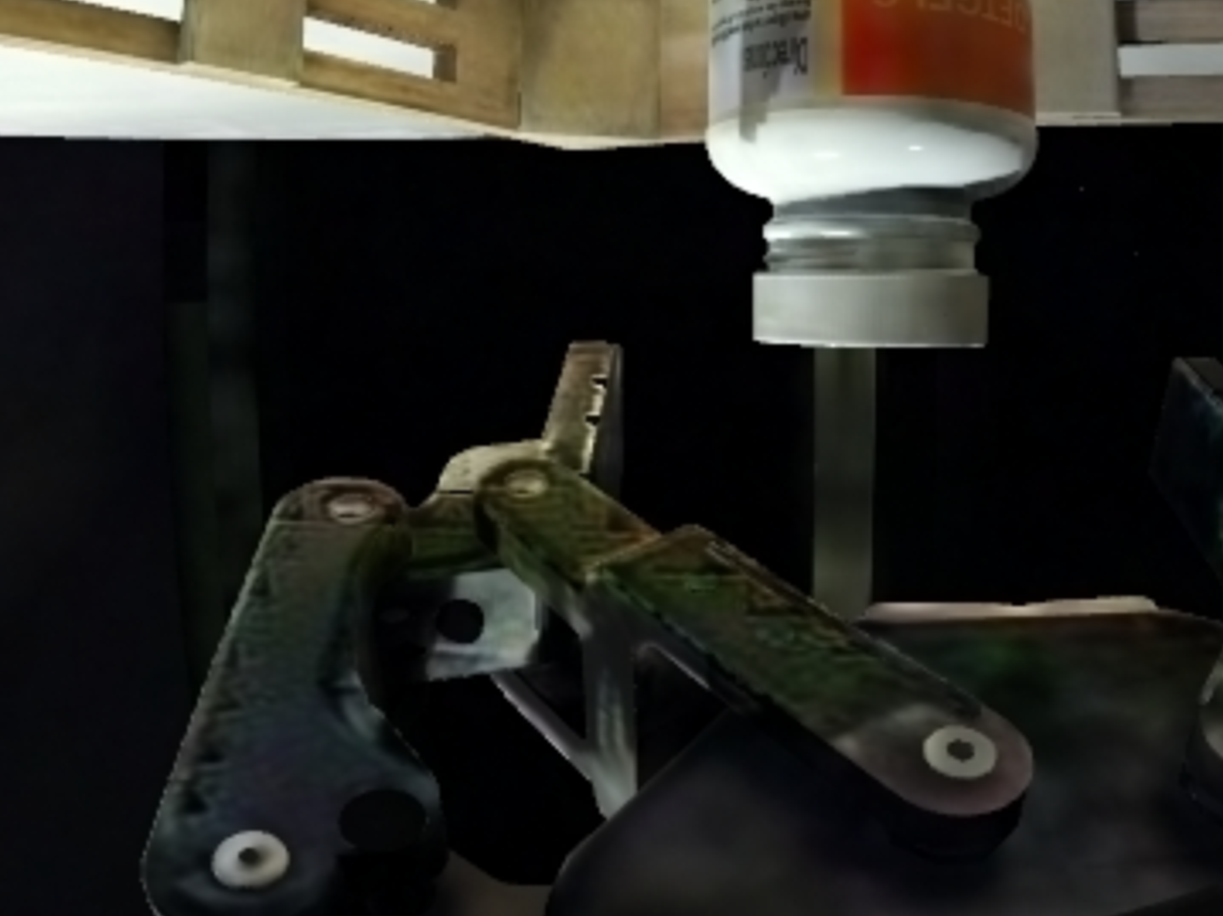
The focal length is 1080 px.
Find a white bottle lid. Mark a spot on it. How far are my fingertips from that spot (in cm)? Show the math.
Where the fingertips would meet: pixel (889, 376), depth ≈ 17.0 cm
White bottle lid: pixel (918, 304), depth ≈ 16.0 cm
Ahead = object depth - fingertip depth = 16.0 - 17.0 = -1.0 cm
Right of the fingertips ≈ 0.2 cm
Down from the fingertips ≈ -1.1 cm
Distance = sqrt(ahead^2 + right^2 + down^2) = sqrt((-1.0)^2 + 0.2^2 + (-1.1)^2) = 1.5 cm
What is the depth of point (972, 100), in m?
0.153
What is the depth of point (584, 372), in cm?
14.5
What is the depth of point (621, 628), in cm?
9.2
